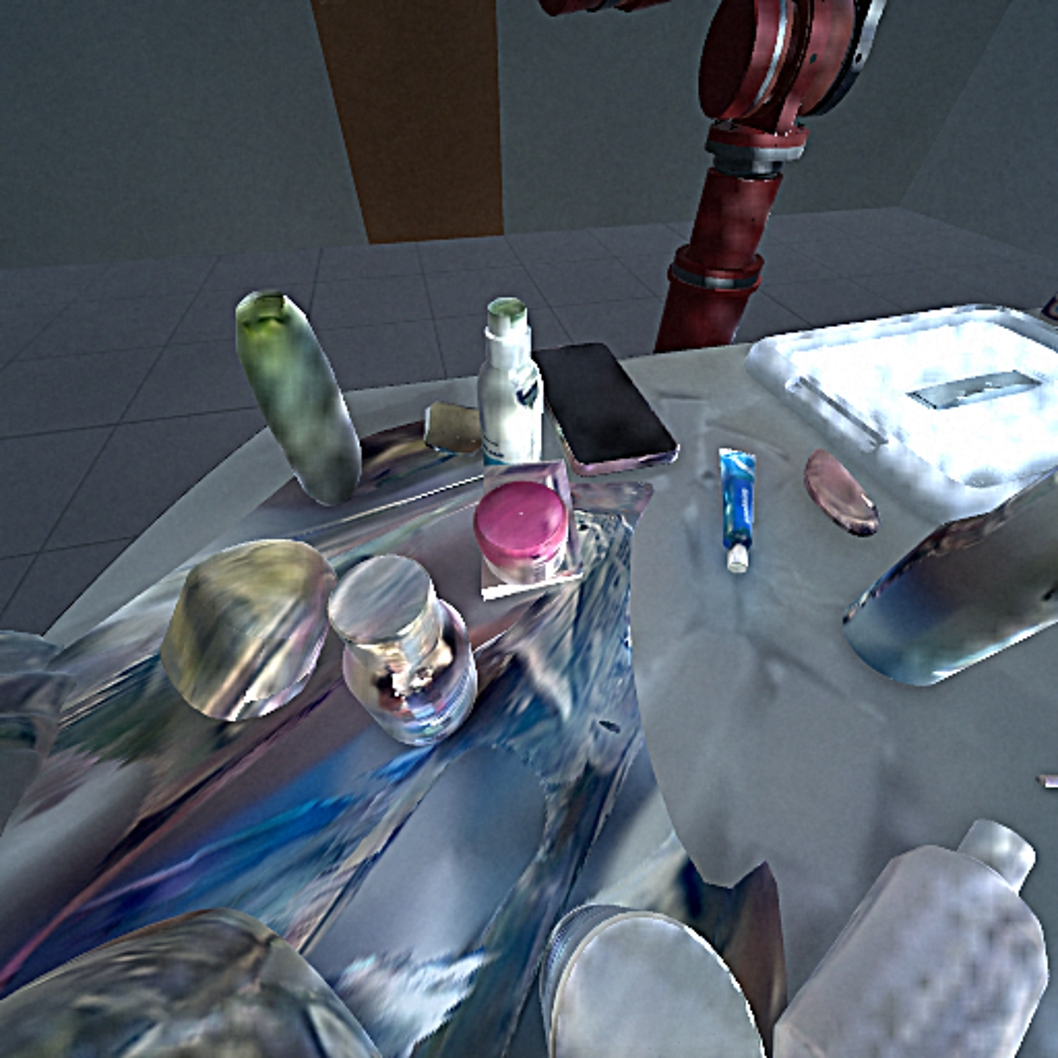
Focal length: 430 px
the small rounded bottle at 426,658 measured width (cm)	4.4
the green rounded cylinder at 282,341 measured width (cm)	4.5
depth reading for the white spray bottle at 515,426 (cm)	25.1
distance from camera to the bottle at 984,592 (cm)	15.7
